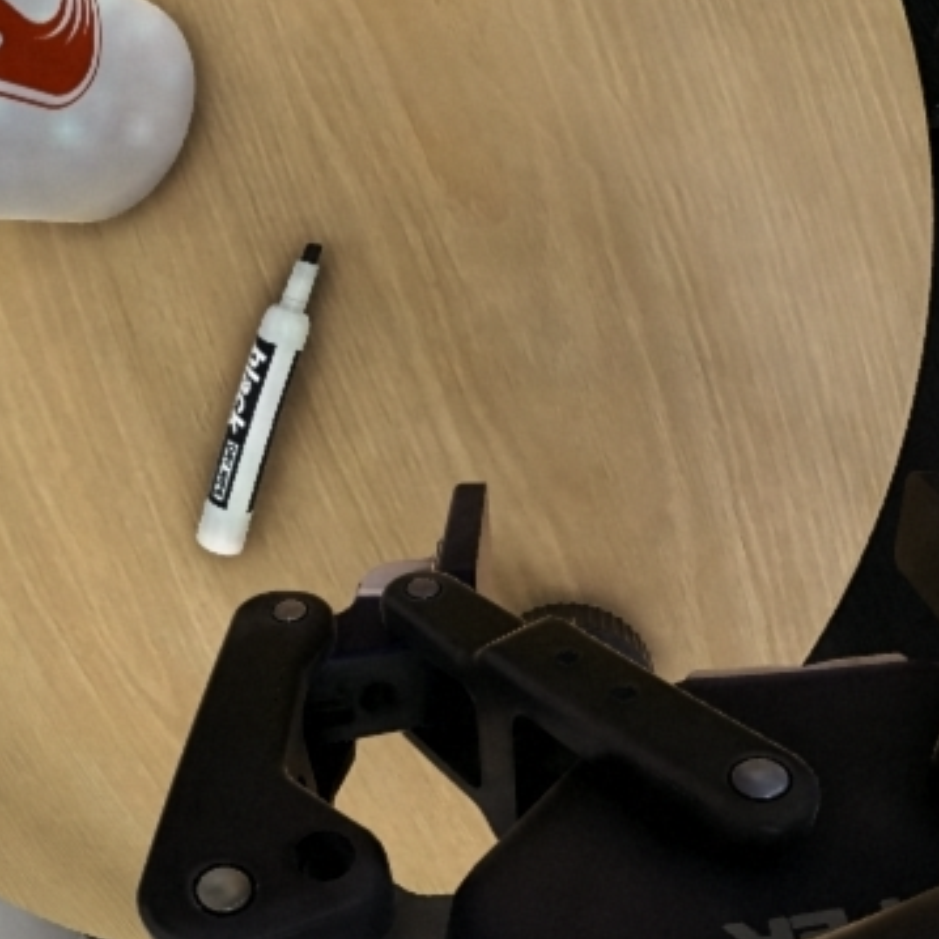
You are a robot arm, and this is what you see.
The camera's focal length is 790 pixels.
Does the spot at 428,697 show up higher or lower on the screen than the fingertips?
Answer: lower
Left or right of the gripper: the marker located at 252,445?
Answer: left
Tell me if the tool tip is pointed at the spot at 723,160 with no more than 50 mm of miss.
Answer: no
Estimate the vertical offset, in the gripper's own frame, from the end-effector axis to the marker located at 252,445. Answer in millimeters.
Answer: 25 mm down
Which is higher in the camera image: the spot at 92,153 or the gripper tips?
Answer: the spot at 92,153
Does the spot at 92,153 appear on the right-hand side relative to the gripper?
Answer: no
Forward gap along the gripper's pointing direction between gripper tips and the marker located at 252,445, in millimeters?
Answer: 95 mm
